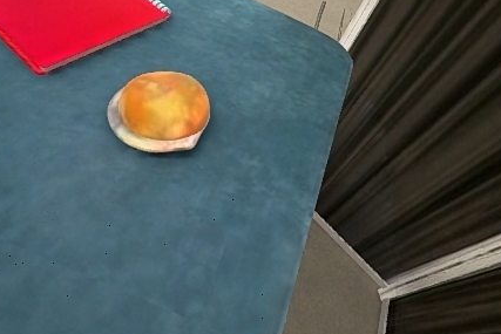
would the orange brown bun at pixel (169, 120) be more than 40 mm across
True or false? Answer: True
What's the range from the camera to the orange brown bun at pixel (169, 120)? Answer: Somewhere near 284 mm.
